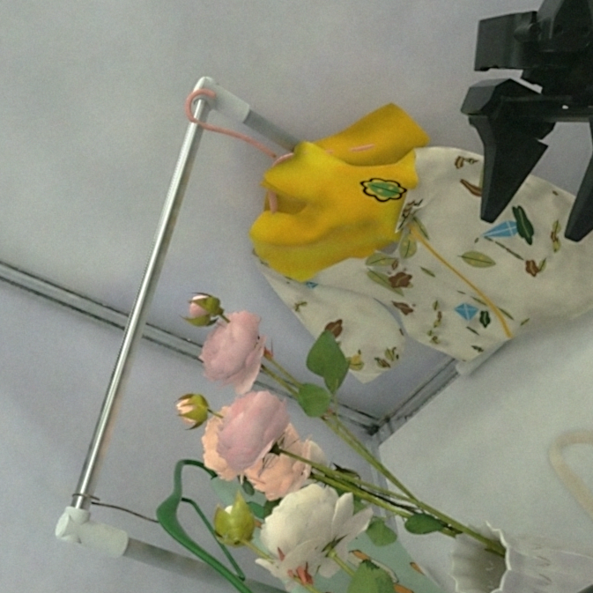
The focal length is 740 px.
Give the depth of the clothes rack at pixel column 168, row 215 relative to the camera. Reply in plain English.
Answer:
The image puts the clothes rack at pixel column 168, row 215 at a depth of 0.733 m.
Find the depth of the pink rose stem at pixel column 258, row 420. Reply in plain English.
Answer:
The depth of the pink rose stem at pixel column 258, row 420 is 0.573 m.
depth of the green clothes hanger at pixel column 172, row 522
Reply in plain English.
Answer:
In camera coordinates, the green clothes hanger at pixel column 172, row 522 has a depth of 0.661 m.
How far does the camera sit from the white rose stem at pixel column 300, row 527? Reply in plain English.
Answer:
The white rose stem at pixel column 300, row 527 lies at roughly 0.453 m from the camera.
